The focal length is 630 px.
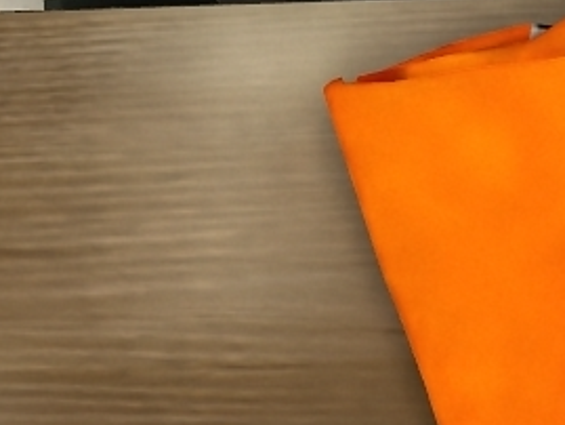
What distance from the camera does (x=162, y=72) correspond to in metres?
0.201

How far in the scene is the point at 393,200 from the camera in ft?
0.567

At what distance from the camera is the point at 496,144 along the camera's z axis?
0.168 meters

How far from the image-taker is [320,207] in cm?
19.2

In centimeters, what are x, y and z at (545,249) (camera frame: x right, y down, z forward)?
(7.3, 1.0, 16.4)

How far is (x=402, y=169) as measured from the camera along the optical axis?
0.566 ft

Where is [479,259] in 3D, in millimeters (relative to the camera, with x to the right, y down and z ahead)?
(56, 13, 168)

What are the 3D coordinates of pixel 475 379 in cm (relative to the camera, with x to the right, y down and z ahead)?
(5.5, 4.7, 16.7)

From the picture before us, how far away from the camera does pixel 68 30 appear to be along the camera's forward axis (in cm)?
20.6

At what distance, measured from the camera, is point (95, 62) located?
20.4cm

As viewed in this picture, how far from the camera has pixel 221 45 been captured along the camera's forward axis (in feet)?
0.650

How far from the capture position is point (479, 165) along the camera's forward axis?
0.169 m

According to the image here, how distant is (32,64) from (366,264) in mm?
116
